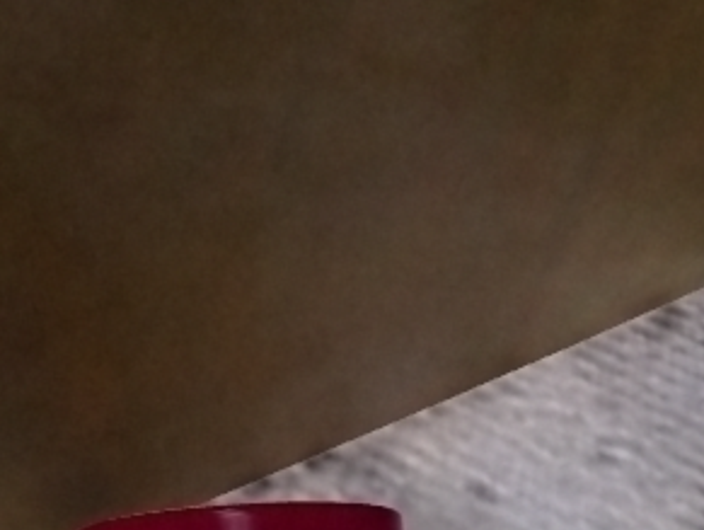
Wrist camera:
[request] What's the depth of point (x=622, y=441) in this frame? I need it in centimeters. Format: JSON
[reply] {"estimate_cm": 18.4}
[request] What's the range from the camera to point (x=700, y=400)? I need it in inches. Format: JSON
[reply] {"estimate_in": 7.5}
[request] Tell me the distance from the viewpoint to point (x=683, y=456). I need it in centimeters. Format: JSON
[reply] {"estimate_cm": 18.4}
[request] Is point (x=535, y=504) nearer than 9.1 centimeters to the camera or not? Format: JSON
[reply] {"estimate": false}
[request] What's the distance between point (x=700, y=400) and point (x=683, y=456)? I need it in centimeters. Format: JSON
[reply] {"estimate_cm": 1.3}
